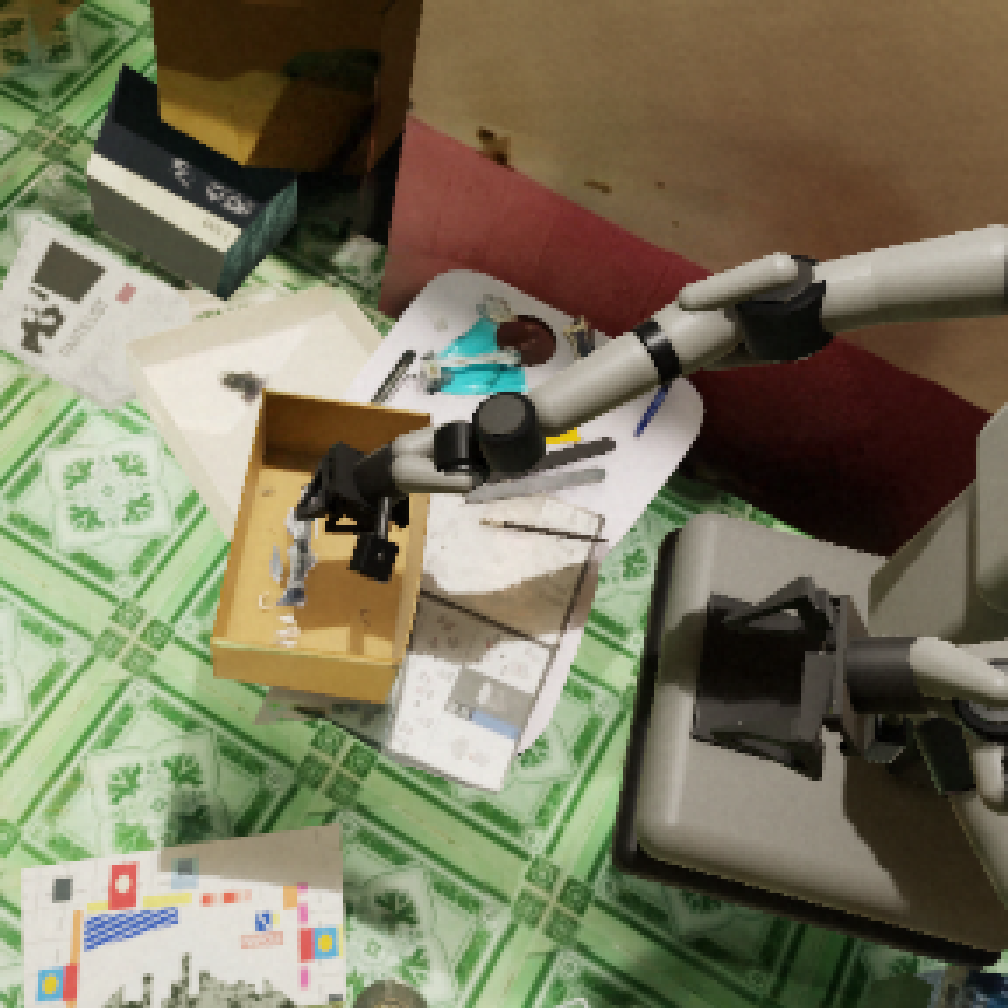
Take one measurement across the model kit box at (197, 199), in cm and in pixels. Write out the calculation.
Actual size: about 31.1 cm
Edges: (98, 136), (274, 248)
Apparent size = sqrt((274 - 98)^2 + (248 - 136)^2) = 209 px
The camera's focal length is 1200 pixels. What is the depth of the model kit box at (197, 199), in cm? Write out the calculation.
Depth = focal length * actual size / apparent size = 1200 * 31.1 / 209 = 178.6 cm
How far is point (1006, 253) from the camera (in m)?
1.013
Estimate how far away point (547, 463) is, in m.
1.464
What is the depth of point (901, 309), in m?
1.067
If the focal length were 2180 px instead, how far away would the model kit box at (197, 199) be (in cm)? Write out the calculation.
Depth = focal length * actual size / apparent size = 2180 * 31.1 / 209 = 324.4 cm
